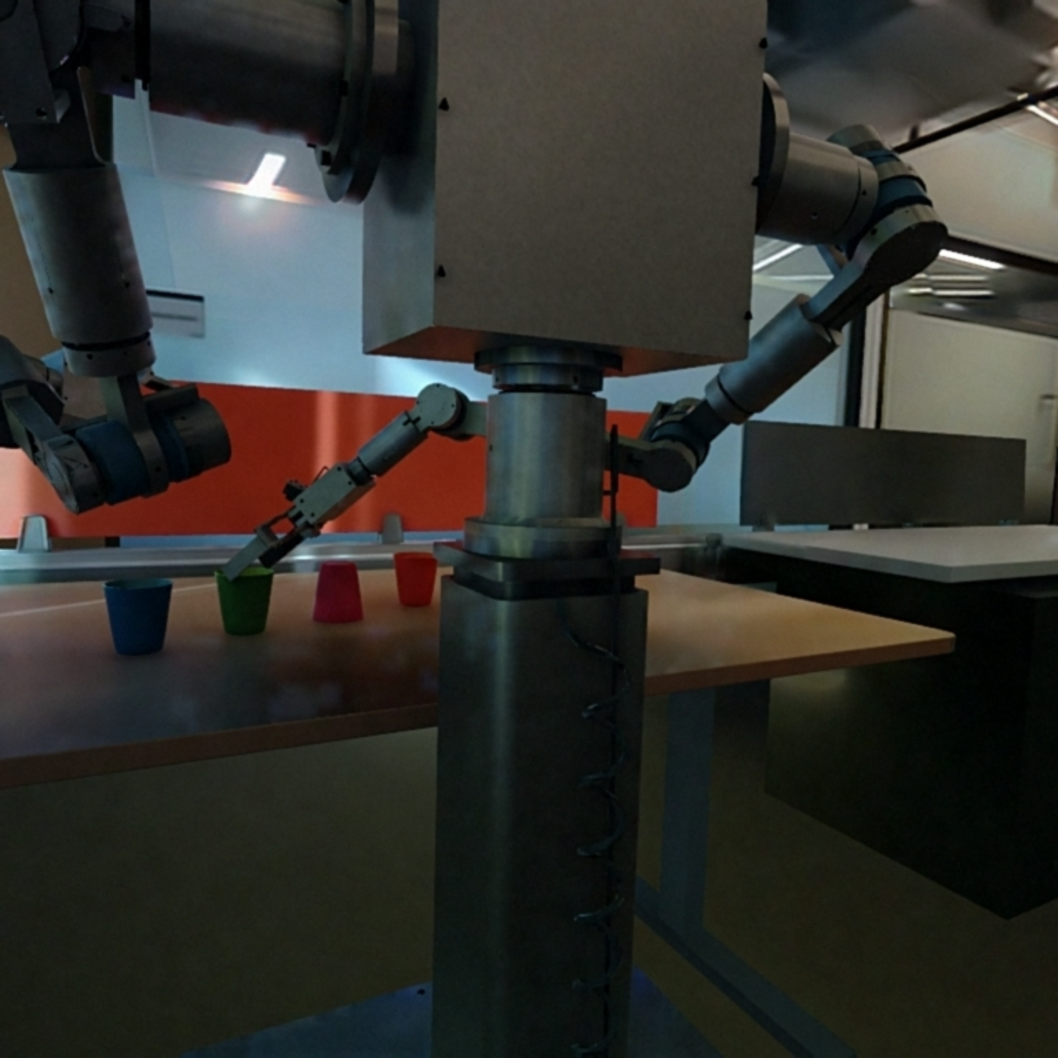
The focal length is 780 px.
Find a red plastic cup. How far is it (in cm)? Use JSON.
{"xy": [416, 572], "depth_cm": 127.5}
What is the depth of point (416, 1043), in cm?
88.3
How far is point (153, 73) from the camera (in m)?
0.478
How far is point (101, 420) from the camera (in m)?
0.689
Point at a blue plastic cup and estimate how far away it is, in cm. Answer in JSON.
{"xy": [146, 598], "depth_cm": 92.5}
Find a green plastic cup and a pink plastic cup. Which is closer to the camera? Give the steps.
Green plastic cup: pixel (244, 593), depth ≈ 103.7 cm
Pink plastic cup: pixel (334, 605), depth ≈ 114.4 cm
Compare the depths: 103.7 < 114.4
Answer: green plastic cup
